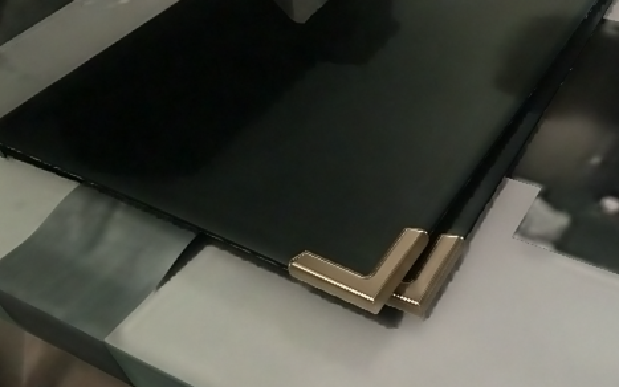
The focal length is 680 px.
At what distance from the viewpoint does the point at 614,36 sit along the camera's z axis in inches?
9.98

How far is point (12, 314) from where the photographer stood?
229mm

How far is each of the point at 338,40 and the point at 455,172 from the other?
0.08 metres

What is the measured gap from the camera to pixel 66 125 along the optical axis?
24.6cm

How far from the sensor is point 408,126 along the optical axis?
0.22 meters

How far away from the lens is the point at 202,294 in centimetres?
19.9

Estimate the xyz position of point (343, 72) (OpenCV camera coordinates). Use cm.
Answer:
(1.3, -4.3, 24.4)

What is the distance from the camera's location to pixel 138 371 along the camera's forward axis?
19.8cm

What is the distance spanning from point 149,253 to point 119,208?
21 mm

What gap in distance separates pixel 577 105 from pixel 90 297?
166 mm

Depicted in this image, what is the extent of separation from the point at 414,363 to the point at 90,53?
198mm

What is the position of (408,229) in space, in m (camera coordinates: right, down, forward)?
(0.028, 0.010, 0.186)

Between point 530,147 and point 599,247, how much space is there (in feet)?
0.15

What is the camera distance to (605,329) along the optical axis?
0.544 feet

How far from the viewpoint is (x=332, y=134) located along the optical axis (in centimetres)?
22.1

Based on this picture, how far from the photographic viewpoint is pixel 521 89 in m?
0.23

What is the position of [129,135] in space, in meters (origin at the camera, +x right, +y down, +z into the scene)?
(-0.056, -0.019, 0.237)
